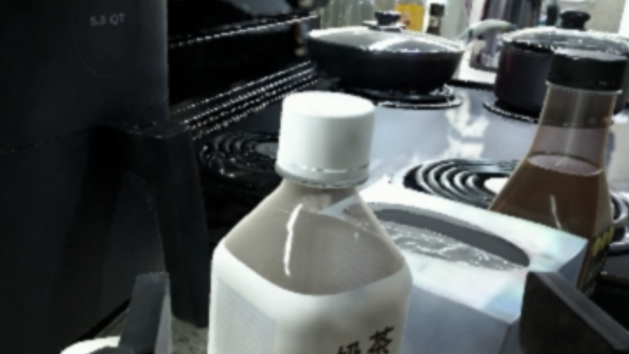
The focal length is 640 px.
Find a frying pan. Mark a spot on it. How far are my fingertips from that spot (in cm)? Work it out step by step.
Where the fingertips would meet: at (336, 282), depth ~ 16.9 cm
Frying pan: at (335, 61), depth ~ 98.6 cm
Forward = object depth - fingertip depth = 98.6 - 16.9 = 81.7 cm
Right of the fingertips ~ 11.5 cm
Down from the fingertips ~ -21.2 cm
Distance = sqrt(forward**2 + right**2 + down**2) = sqrt(81.7**2 + 11.5**2 + (-21.2)**2) = 85.2 cm
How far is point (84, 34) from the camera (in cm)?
36.2
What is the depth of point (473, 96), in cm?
106.1
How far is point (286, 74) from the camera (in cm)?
105.6
